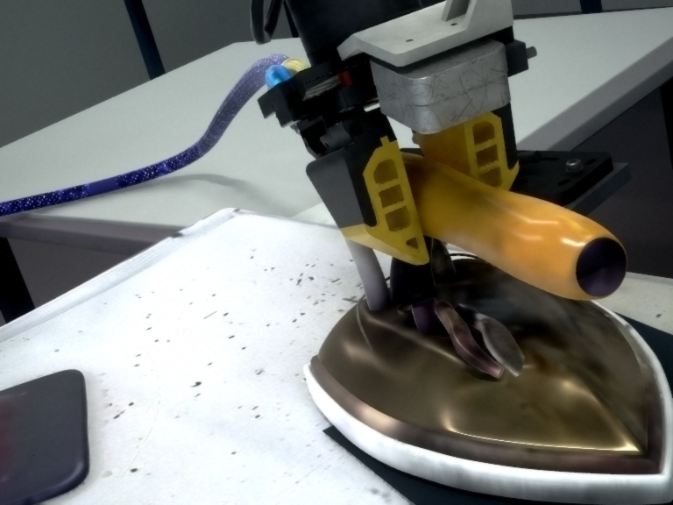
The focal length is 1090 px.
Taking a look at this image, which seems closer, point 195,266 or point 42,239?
point 195,266

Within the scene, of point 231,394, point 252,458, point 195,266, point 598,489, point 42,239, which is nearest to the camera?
point 598,489

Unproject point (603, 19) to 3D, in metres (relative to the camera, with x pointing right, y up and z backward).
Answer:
(0.383, 0.334, -1.561)

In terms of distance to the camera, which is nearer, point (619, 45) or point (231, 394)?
point (231, 394)

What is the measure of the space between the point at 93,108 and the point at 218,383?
142.6cm

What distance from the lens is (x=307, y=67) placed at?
2.155 ft

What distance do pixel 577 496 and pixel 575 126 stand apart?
761mm

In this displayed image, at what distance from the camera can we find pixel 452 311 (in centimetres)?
48.9

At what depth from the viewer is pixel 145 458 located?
1.818ft

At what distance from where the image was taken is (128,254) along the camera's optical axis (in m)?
1.255

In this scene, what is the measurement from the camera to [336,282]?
0.695m

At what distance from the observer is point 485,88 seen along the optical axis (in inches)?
16.16

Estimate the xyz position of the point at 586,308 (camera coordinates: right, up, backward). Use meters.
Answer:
(0.117, -0.026, -0.510)

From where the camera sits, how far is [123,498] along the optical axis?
1.720 ft

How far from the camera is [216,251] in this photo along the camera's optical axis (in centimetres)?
80.7

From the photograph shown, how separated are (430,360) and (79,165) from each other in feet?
3.893

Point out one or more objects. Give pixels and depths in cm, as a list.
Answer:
- clothes iron [543, 365]: 45.0 cm

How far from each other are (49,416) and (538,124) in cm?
74.1
